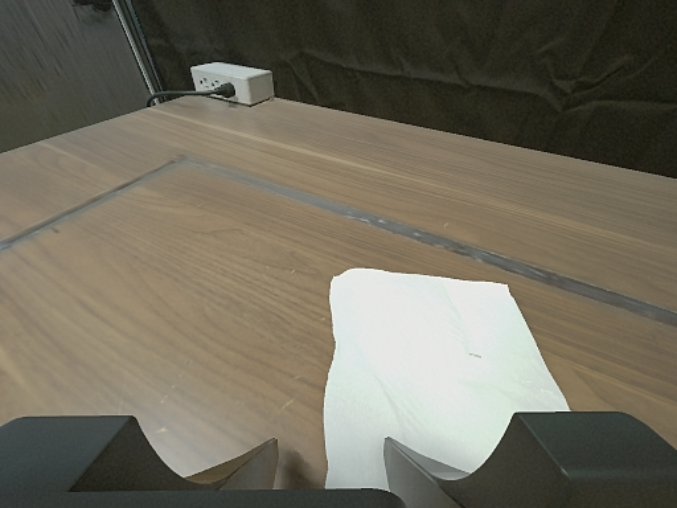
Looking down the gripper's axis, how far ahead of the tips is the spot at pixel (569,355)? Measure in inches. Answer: 2.1 inches.
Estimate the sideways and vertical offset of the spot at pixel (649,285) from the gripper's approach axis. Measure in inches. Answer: 10.2 inches right and 1.3 inches up.
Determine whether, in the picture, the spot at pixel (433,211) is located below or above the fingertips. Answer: Above.
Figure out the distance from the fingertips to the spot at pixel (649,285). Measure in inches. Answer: 11.1 inches.
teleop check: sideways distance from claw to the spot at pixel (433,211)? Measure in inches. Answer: 4.2 inches right.
